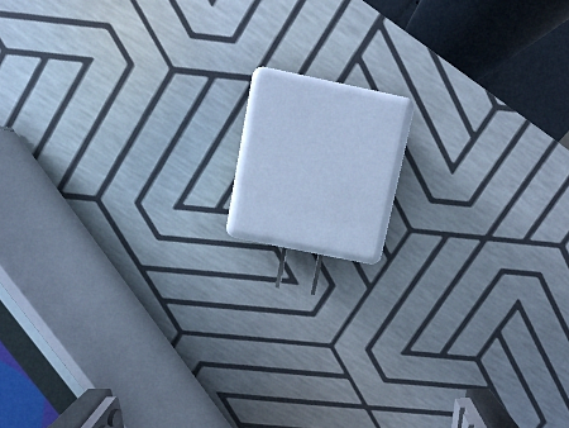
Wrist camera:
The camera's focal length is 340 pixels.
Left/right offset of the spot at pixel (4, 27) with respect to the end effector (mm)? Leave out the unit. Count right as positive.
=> -109
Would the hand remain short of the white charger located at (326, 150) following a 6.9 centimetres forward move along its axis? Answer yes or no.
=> no
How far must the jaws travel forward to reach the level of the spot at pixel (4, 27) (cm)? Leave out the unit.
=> 7.2
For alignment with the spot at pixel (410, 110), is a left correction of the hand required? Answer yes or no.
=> no
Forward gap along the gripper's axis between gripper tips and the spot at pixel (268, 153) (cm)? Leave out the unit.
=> 3.7
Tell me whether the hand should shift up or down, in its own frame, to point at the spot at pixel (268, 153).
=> up
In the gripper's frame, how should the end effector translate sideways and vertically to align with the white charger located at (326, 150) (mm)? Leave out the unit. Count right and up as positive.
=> [8, 59]
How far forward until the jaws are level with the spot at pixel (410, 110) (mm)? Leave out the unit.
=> 40
